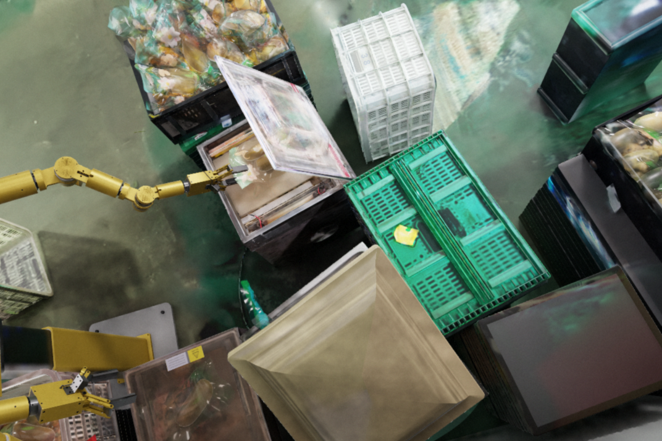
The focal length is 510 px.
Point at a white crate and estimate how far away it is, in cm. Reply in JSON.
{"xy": [380, 52], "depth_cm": 204.3}
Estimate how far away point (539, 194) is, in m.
1.961
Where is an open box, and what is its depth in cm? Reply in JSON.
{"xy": [288, 150], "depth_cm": 159.3}
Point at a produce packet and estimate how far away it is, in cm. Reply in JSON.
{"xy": [252, 20], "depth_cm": 179.1}
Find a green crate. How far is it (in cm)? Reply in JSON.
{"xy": [431, 197], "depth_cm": 172.2}
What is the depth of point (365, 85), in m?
2.014
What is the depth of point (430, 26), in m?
2.689
